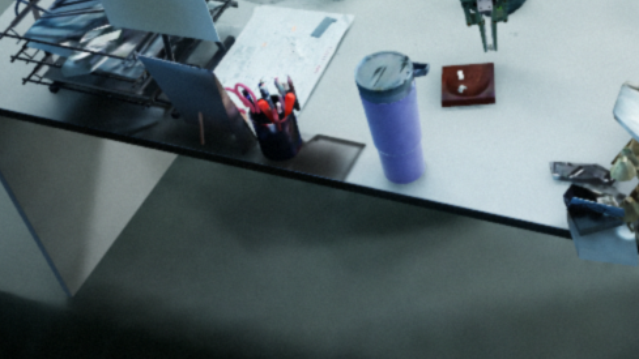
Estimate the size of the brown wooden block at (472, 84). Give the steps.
Physical span ≈ 10.3 cm
Edge pixels: (441, 86), (495, 83)
Span in pixels = sqrt((495 - 441)^2 + (86 - 83)^2) = 54 px
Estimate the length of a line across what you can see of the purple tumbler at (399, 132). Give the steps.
Physical span ≈ 8.8 cm
Edge pixels: (372, 138), (421, 129)
Span in pixels = sqrt((421 - 372)^2 + (138 - 129)^2) = 50 px
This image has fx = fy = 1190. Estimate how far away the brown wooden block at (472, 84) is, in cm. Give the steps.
Distance = focal length * physical span / span in pixels = 1190 * 10.3 / 54 = 227.0 cm
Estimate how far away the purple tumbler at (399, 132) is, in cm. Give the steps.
Distance = focal length * physical span / span in pixels = 1190 * 8.8 / 50 = 209.4 cm
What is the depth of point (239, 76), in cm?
239.6
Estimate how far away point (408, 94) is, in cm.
200.2
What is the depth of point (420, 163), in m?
2.14
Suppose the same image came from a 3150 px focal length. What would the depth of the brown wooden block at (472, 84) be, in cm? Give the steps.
Distance = focal length * physical span / span in pixels = 3150 * 10.3 / 54 = 600.8 cm
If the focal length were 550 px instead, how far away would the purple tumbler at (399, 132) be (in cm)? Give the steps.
Distance = focal length * physical span / span in pixels = 550 * 8.8 / 50 = 96.8 cm
